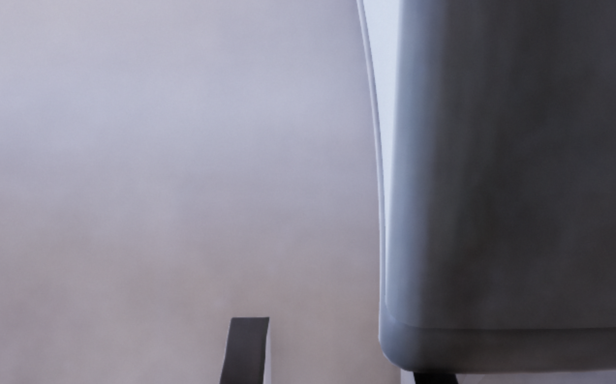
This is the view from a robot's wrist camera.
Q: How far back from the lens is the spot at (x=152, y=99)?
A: 27.8 centimeters from the camera.
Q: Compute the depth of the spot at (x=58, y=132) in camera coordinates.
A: Estimated at 26.4 centimeters.
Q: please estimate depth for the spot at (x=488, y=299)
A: 12.9 centimeters or so.
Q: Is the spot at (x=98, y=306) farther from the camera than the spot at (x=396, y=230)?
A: Yes
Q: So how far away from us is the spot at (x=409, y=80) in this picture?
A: Approximately 11.4 centimeters.
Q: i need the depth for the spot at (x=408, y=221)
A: Roughly 12.3 centimeters from the viewpoint.
